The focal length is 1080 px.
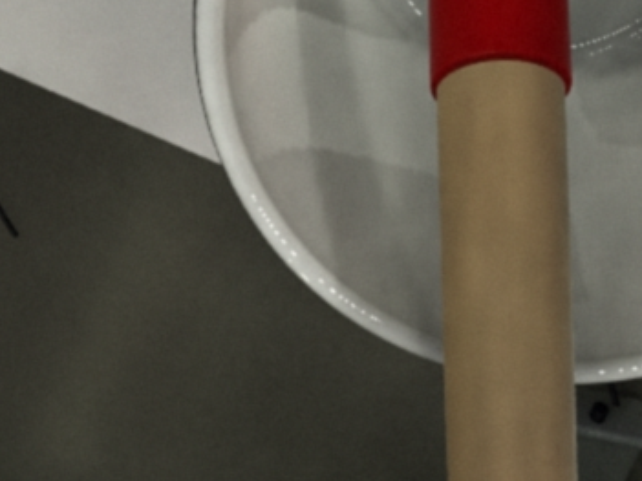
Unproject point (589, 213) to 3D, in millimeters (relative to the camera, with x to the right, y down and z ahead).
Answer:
(41, -4, 161)

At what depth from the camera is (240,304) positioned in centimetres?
119.3

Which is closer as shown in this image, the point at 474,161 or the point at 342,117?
the point at 474,161

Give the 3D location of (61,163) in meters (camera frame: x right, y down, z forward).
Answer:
(-0.257, -0.076, 1.124)

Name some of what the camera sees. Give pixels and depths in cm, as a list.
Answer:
- wooden marker (525, 372): 10.5 cm

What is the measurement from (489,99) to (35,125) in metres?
1.036

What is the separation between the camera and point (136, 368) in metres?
1.264

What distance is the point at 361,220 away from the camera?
14.5 centimetres

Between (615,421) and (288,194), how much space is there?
108.7 cm

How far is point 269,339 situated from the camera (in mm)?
1215

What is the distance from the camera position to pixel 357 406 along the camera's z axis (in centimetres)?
125.4

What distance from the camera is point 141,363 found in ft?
4.127

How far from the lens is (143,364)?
1259 mm

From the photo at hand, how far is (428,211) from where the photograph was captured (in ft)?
0.516

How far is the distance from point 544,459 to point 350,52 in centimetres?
8.9

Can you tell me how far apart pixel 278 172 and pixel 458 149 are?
25 millimetres

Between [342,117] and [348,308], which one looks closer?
[348,308]
